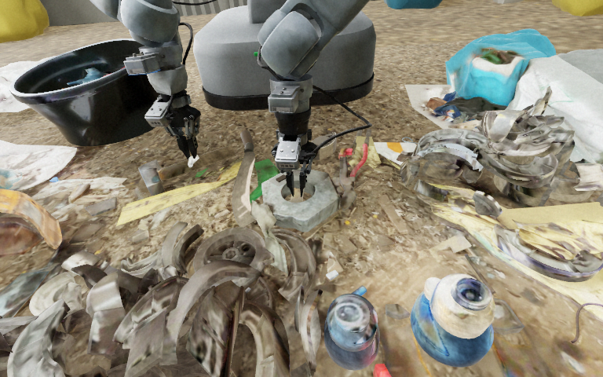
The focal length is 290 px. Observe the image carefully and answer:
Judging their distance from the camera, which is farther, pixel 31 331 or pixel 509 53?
pixel 509 53

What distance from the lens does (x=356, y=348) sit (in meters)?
0.348

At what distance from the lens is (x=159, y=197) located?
691mm

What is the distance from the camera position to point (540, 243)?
0.541 metres

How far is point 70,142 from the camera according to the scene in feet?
3.152

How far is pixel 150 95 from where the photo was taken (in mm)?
941

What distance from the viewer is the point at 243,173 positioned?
730 millimetres

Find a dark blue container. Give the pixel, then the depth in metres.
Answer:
(352, 323), 0.343 metres

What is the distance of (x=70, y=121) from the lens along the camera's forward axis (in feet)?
2.805

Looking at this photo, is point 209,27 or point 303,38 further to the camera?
point 209,27

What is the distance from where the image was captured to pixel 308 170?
0.575 metres

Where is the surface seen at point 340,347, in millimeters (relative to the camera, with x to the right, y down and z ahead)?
(49, 201, 363)

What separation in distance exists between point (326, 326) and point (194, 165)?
53.7cm

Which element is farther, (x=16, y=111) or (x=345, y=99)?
(x=16, y=111)

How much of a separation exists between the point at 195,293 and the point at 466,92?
3.373 ft

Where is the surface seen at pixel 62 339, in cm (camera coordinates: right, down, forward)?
(-37.0, 23.4, 44.3)

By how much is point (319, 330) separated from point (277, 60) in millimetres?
411

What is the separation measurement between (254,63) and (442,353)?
78.9 centimetres
